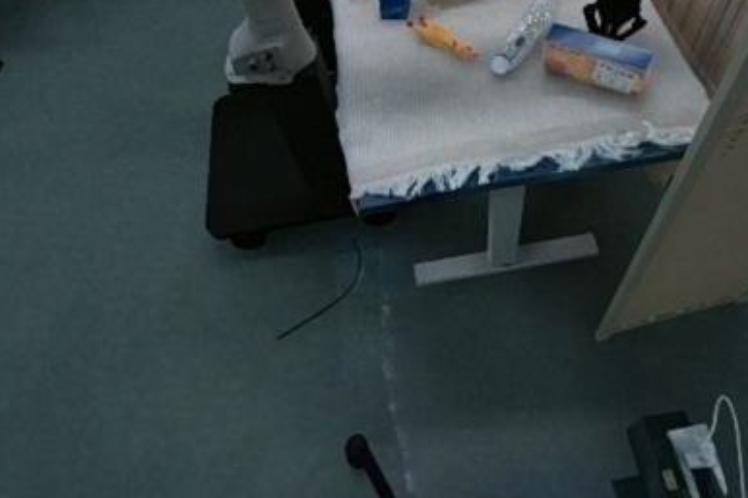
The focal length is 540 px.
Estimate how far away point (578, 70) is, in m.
1.096
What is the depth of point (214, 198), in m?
1.852
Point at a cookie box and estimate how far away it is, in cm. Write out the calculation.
Location: (619, 72)
Endpoints: (542, 42), (647, 75)
Apparent span = sqrt((647 - 542)**2 + (75 - 42)**2) = 110 px
Real span ~ 20.6 cm
Distance from the camera = focal length * real span / apparent span = 540 * 20.6 / 110 = 101.1 cm
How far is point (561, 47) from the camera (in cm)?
105.7
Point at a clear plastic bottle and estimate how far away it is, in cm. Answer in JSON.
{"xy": [514, 51], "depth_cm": 112.1}
